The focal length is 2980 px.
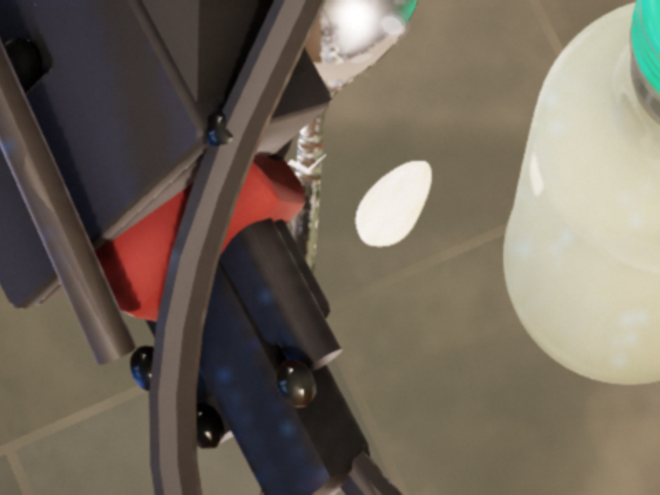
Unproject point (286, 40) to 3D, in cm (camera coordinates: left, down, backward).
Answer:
(0.4, -2.0, -29.2)

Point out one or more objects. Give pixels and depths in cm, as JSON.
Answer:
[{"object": "seed", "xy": [409, 184], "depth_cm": 59.2}]

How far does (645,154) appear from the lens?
472mm

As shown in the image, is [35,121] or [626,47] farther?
[626,47]

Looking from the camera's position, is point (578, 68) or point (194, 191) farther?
point (578, 68)

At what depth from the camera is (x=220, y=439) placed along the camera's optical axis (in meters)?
0.314

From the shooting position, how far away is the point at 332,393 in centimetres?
30.9

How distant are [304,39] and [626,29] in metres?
0.199

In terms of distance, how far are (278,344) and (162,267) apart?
0.014 meters

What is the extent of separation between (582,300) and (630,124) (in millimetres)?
64

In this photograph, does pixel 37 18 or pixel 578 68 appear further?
pixel 578 68

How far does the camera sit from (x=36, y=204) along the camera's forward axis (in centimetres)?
29.8

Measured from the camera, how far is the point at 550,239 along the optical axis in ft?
1.679

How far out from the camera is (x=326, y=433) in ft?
1.004

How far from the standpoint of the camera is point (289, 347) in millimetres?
306

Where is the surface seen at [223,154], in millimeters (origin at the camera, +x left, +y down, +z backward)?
(11, -9, -294)

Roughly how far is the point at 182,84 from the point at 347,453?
4.2 cm

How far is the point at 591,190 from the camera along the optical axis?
1.588ft
